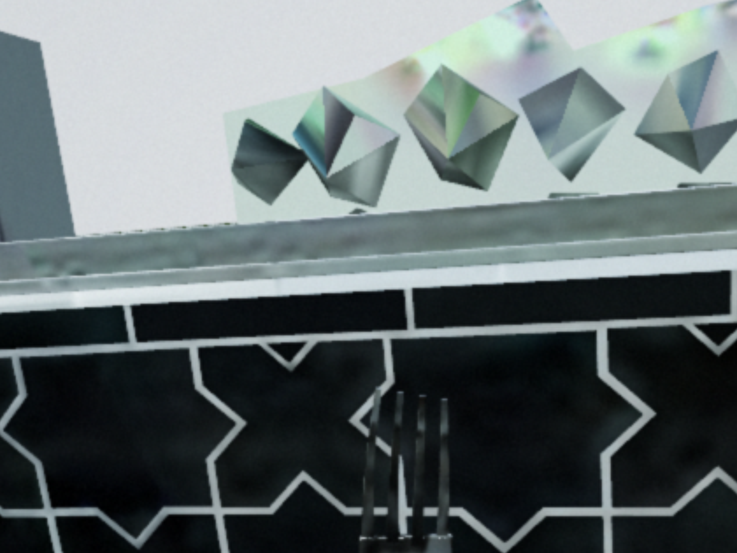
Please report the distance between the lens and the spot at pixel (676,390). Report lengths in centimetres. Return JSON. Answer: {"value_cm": 29.0}
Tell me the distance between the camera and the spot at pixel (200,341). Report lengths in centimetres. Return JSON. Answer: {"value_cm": 34.3}
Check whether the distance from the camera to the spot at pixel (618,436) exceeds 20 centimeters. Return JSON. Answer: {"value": true}
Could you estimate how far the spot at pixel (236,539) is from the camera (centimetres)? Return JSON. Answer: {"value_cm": 35.7}
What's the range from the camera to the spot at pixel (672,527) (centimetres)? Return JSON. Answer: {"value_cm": 30.0}
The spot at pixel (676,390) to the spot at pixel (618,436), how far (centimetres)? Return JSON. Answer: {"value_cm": 3.6}
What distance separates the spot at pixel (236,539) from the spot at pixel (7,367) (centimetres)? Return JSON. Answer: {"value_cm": 16.4}
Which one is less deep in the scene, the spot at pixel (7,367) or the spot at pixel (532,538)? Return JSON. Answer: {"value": "spot at pixel (532,538)"}
